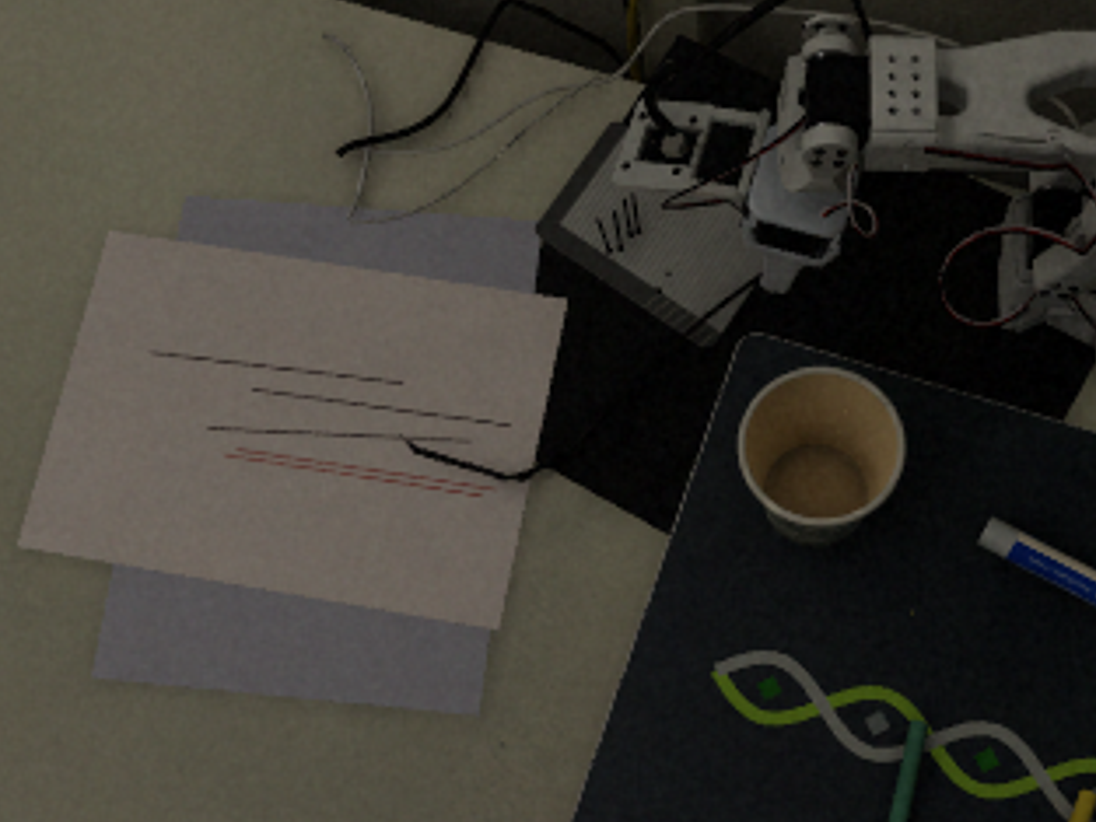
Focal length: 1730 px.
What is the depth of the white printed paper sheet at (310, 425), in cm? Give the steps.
Actual size ≈ 27.8 cm
Opposite edges: (63, 383), (531, 464)
Size in the image = √((531 − 63)² + (464 − 383)²) = 475 px
Depth = focal length × actual size ÷ size in the image = 1730 × 27.8 ÷ 475 = 101.3 cm
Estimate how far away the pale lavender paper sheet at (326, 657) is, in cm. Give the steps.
Actual size ≈ 21.6 cm
Opposite edges: (101, 620), (482, 683)
Size in the image = √((482 − 101)² + (683 − 620)²) = 386 px
Depth = focal length × actual size ÷ size in the image = 1730 × 21.6 ÷ 386 = 96.8 cm
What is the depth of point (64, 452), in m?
0.98
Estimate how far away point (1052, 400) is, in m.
0.95
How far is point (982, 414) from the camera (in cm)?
95.4
